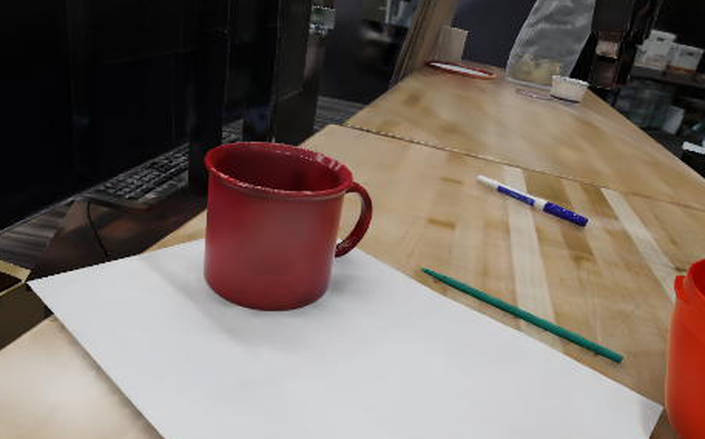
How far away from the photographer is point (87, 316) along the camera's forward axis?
0.929 ft

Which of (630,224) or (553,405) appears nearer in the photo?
(553,405)

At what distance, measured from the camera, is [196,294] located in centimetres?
32.3

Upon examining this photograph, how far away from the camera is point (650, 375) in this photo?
0.331 m

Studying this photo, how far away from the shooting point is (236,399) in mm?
248

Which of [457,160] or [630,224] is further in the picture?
[457,160]

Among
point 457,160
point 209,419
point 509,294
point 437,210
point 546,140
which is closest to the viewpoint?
point 209,419

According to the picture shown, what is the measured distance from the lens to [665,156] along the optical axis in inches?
39.91

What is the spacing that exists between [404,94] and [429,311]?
84.2 cm

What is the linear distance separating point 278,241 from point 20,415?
0.140m

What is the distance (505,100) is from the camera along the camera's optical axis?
1.305 m

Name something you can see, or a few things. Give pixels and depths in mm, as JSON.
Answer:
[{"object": "marker", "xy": [536, 202], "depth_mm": 582}, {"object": "small dark red cup", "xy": [300, 219], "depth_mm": 296}, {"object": "green pencil", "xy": [568, 335], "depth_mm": 348}]

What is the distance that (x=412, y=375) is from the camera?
289 mm

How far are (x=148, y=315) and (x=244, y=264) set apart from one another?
5.7 cm

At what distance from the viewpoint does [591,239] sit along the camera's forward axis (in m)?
0.531

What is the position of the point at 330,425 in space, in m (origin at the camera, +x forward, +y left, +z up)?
(0.245, 0.010, -0.095)

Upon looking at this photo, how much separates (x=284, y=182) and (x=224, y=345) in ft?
0.415

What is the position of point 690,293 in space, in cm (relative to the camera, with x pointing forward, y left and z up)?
(26.4, -16.9, -3.7)
